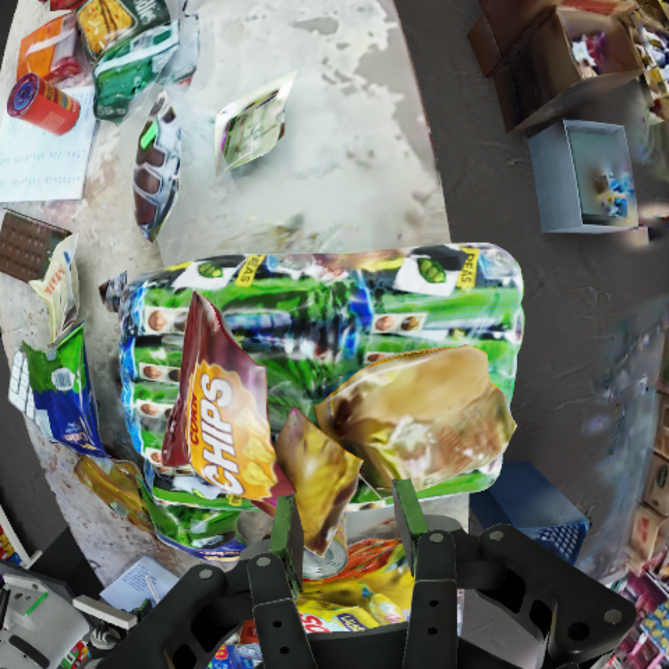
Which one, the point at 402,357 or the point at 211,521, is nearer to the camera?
the point at 402,357

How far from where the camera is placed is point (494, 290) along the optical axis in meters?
0.268

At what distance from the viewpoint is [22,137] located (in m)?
0.310

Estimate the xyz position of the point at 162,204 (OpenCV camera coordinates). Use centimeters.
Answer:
(-15.6, -11.6, 28.9)

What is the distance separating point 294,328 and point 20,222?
0.392 meters

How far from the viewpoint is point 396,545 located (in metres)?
0.372

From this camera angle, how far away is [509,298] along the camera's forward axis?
270 millimetres

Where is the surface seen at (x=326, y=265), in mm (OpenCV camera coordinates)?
(-6, -53, 278)

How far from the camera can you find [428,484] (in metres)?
0.252

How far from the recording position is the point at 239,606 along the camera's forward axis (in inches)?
3.66

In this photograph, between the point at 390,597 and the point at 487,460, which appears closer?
the point at 487,460

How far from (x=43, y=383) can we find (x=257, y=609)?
1.233ft

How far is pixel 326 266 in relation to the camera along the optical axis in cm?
27.7

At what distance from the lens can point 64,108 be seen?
28.0cm

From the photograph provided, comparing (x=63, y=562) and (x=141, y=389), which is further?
(x=63, y=562)

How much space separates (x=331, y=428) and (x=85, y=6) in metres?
0.518

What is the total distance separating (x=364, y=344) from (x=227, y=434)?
4.74 inches
